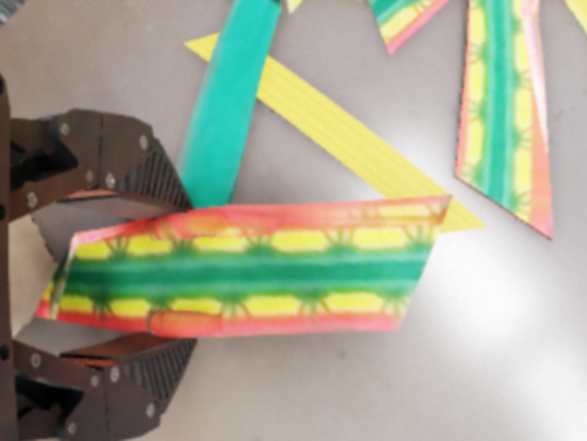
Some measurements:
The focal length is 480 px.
Depth of the yellow strip seen at column 409, row 179 from the viewer? In cm, please. Answer: Close to 23.2 cm.
How far apart are the jaw tips and the green strip seen at column 221, row 146? In cm, please. Answer: 7.6 cm from the fingertips.
Is it a move to the right to line the TCP up with the yellow strip seen at column 409, row 179? Answer yes or no. Answer: Yes.
